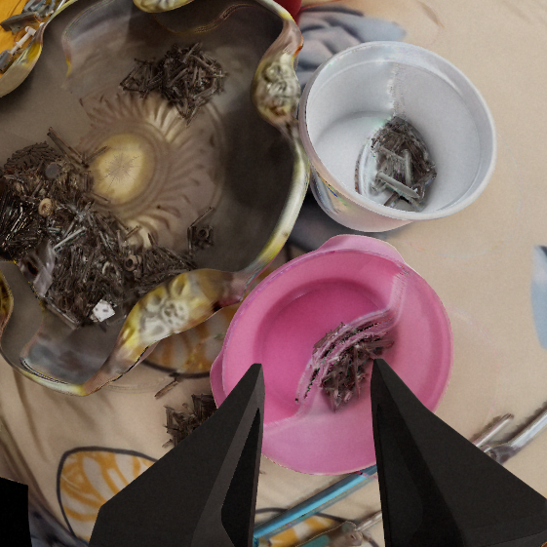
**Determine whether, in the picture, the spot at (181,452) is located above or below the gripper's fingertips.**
below

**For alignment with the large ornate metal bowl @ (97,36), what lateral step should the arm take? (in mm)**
left 195 millimeters

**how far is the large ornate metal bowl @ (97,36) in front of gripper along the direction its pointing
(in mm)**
245 millimeters

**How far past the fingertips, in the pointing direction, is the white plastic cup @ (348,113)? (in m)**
0.203 meters

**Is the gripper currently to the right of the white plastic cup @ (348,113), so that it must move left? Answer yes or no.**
no

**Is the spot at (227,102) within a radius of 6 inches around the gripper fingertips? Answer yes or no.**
no

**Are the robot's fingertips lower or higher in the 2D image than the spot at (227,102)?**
lower

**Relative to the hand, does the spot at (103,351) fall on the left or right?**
left

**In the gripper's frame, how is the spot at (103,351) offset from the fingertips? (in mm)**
left 148 millimeters; down 78 millimeters; forward 85 millimeters

